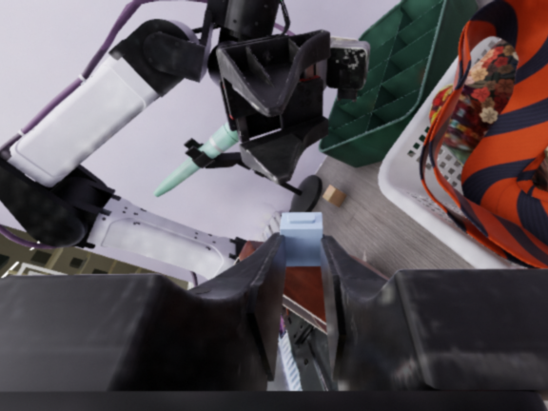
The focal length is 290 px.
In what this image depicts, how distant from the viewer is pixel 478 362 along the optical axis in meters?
0.026

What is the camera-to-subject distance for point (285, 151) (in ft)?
0.849

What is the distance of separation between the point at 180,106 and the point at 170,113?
28mm

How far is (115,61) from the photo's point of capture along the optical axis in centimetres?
30.9

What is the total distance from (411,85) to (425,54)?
60 millimetres

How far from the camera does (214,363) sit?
0.053m

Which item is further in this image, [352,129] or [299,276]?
[352,129]

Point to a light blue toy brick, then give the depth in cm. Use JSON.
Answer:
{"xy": [309, 228], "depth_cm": 13.5}

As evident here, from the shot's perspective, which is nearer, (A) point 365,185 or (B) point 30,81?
(A) point 365,185

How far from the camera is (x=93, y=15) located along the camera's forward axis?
0.604 metres

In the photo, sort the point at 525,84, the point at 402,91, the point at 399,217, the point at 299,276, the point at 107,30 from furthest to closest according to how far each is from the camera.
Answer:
the point at 107,30, the point at 402,91, the point at 399,217, the point at 299,276, the point at 525,84

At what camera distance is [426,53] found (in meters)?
0.470

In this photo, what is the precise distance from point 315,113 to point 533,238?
0.723 ft

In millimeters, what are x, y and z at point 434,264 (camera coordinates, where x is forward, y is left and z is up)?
(339, -197, -71)

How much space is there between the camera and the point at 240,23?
30.3 cm

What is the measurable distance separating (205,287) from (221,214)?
0.747 m

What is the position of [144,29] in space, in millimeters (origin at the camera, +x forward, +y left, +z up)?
(297, 123, 170)

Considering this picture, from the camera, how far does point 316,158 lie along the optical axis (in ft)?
2.639
